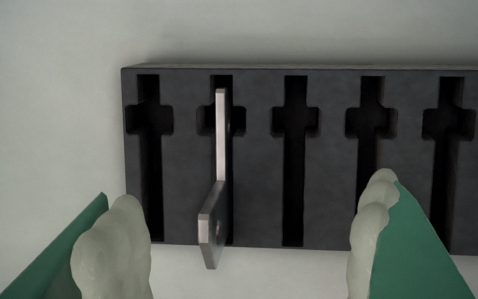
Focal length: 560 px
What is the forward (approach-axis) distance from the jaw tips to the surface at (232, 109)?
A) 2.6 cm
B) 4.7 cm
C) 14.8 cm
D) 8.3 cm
B) 4.7 cm
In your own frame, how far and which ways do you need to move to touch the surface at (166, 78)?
left 1.9 cm, up 1.7 cm, forward 4.0 cm
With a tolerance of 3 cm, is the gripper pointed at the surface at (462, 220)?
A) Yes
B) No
B) No
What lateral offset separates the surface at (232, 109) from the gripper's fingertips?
left 0.6 cm
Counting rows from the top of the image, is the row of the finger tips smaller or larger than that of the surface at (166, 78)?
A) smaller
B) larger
B) larger
